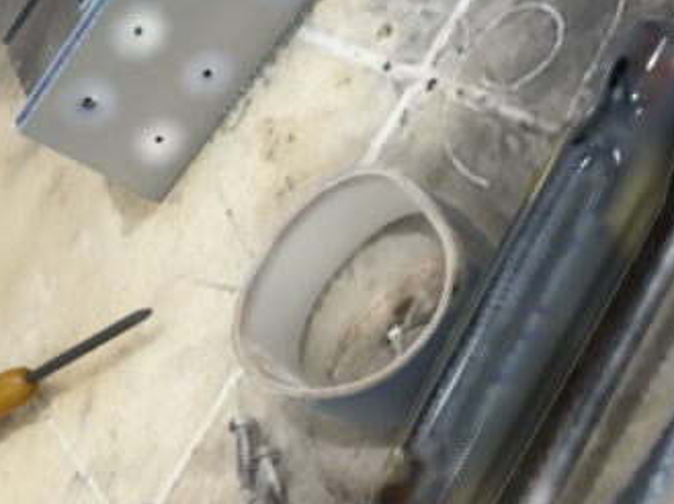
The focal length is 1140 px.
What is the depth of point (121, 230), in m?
0.304
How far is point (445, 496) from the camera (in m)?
0.167
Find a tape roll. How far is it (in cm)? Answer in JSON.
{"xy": [316, 234], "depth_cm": 22.4}
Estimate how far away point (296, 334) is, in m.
0.229
